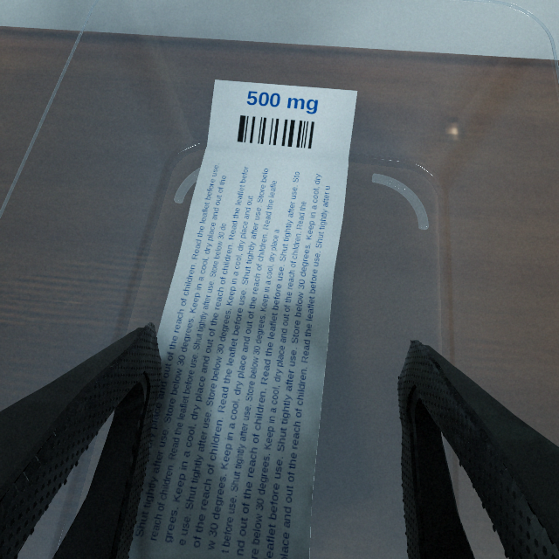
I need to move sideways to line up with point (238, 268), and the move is 0.6 inches to the left.
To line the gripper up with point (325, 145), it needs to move 0.4 inches to the right.
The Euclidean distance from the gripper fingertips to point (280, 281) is 0.9 inches.
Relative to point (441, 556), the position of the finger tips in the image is higher.
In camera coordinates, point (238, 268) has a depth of 4.7 inches.
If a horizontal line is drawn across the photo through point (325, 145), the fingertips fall below it.
